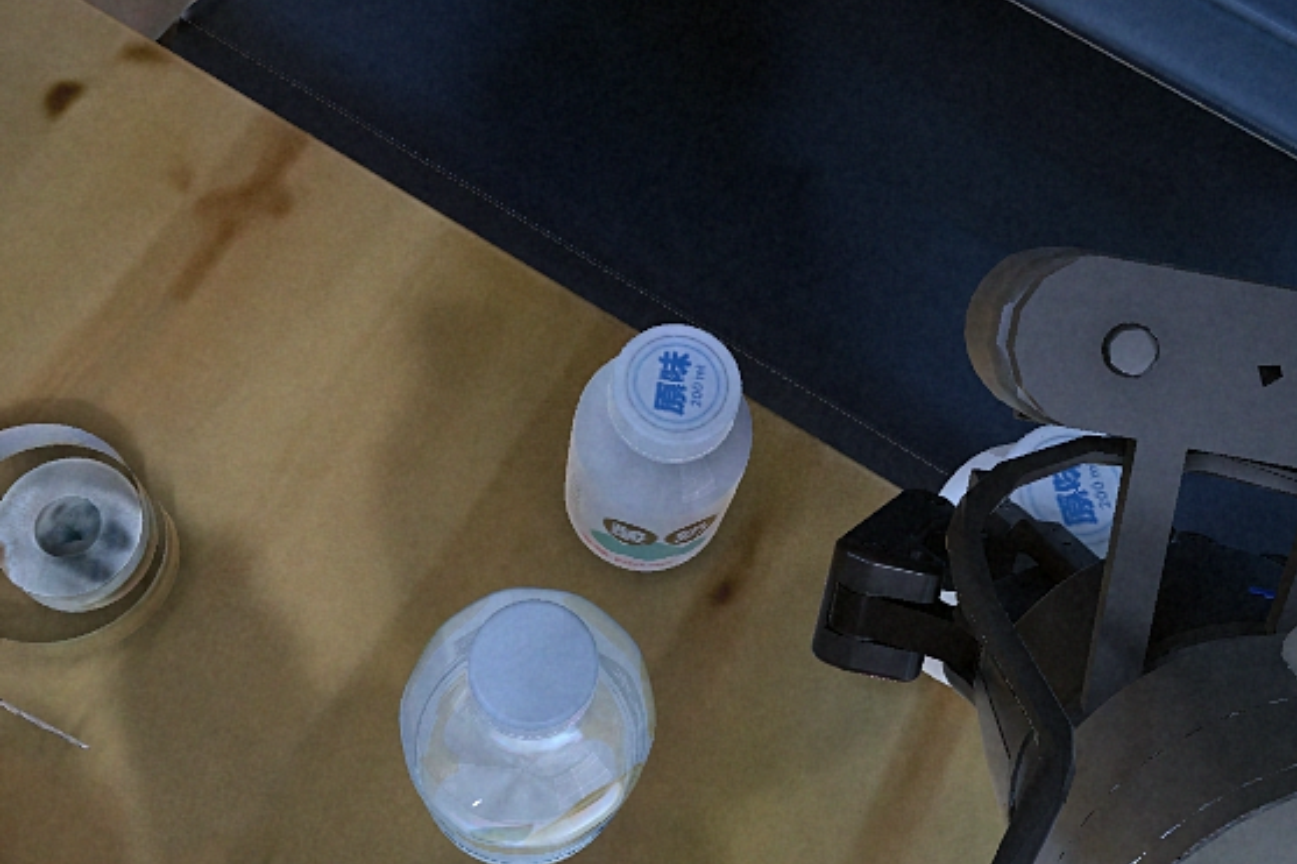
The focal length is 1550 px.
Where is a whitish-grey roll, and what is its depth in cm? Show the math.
Position in the image: (96, 513)
Endpoints: (79, 458), (79, 611)
Span in pixels = 611 - 458 = 153 px
Real span ≈ 5.2 cm
Distance from the camera = focal length * real span / span in pixels = 1550 * 5.2 / 153 = 52.7 cm
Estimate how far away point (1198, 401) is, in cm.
23.6
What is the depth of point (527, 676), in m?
0.345
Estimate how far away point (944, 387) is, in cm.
84.1
